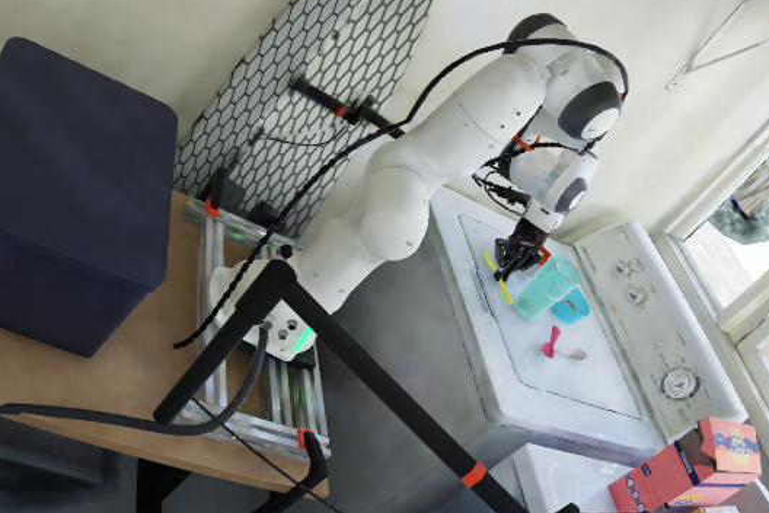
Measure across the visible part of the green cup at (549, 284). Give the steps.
Actual size ≈ 16.2 cm
Edge pixels: (520, 314), (572, 262)
Size in the image = √((572 - 520)² + (314 - 262)²) = 74 px
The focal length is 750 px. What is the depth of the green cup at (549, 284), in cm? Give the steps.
Distance from the camera = focal length × actual size / size in the image = 750 × 16.2 / 74 = 164.2 cm
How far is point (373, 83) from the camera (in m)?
1.607
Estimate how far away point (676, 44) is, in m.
1.724
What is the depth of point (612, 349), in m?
1.782
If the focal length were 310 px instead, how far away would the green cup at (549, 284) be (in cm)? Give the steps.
Distance from the camera = focal length × actual size / size in the image = 310 × 16.2 / 74 = 67.9 cm
